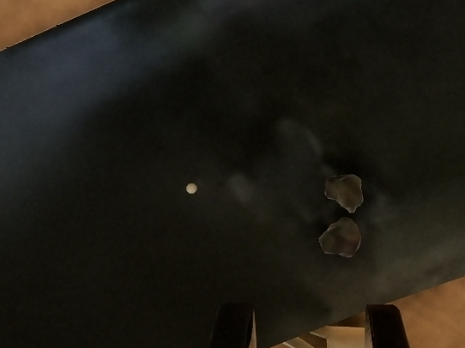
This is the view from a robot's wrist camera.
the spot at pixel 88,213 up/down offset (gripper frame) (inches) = up 0.4
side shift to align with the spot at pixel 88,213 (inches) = left 2.2
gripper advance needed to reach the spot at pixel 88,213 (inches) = 1.7
